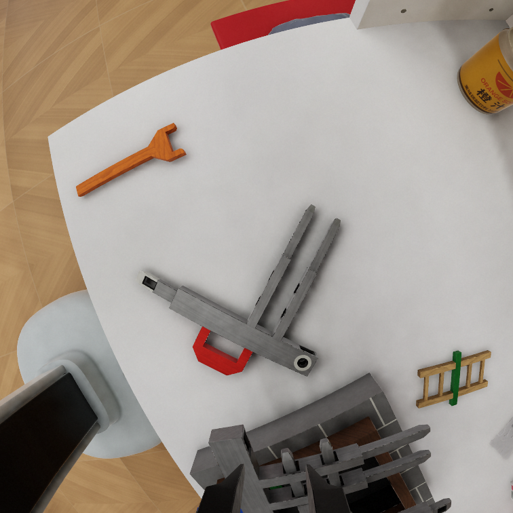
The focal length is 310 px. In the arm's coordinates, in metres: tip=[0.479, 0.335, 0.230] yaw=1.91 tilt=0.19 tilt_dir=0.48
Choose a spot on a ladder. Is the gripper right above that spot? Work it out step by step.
Ladder: pixel (457, 361)
Spot straight below the gripper: (272, 368)
Offset right in the image ≈ 0.185 m
Offset up in the image ≈ -0.006 m, after correcting for the viewing angle (in raw pixels, the point is above the landing spot)
Image right, in the arm's axes = (cos(yaw), sin(yaw)) = (cos(1.91), sin(1.91)) = (-0.333, 0.943)
Image up, in the arm's axes = (-sin(yaw), cos(yaw)) = (-0.943, -0.333)
Move = offset right * image right + offset up * image up = 0.185 * (-0.333, 0.943) + (-0.006) * (-0.943, -0.333) = (-0.056, 0.176) m
Target = tip + move = (0.479, 0.335) + (-0.056, 0.176) = (0.423, 0.511) m
Length of the move = sqrt((-0.056)^2 + 0.176^2) = 0.185 m
Lined up (within 0.02 m)? 0.185 >= 0.02, so no
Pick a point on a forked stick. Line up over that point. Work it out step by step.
Forked stick: pixel (156, 146)
Spot straight below the gripper: (272, 368)
Offset right in the image ≈ -0.101 m
Offset up in the image ≈ 0.198 m
Image right, in the arm's axes = (cos(yaw), sin(yaw)) = (cos(1.91), sin(1.91)) = (-0.333, 0.943)
Image up, in the arm's axes = (-sin(yaw), cos(yaw)) = (-0.943, -0.333)
Move = offset right * image right + offset up * image up = -0.101 * (-0.333, 0.943) + 0.198 * (-0.943, -0.333) = (-0.153, -0.161) m
Target = tip + move = (0.479, 0.335) + (-0.153, -0.161) = (0.326, 0.174) m
Length of the move = sqrt((-0.153)^2 + (-0.161)^2) = 0.222 m
Lined up to begin with (within 0.02 m)? 0.222 >= 0.02, so no
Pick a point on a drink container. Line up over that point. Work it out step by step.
Drink container: pixel (508, 79)
Spot straight below the gripper: (272, 368)
Offset right in the image ≈ 0.207 m
Offset up in the image ≈ 0.259 m
Image right, in the arm's axes = (cos(yaw), sin(yaw)) = (cos(1.91), sin(1.91)) = (-0.333, 0.943)
Image up, in the arm's axes = (-sin(yaw), cos(yaw)) = (-0.943, -0.333)
Move = offset right * image right + offset up * image up = 0.207 * (-0.333, 0.943) + 0.259 * (-0.943, -0.333) = (-0.313, 0.109) m
Target = tip + move = (0.479, 0.335) + (-0.313, 0.109) = (0.166, 0.444) m
Length of the move = sqrt((-0.313)^2 + 0.109^2) = 0.331 m
Lined up to begin with (within 0.02 m)? 0.331 >= 0.02, so no
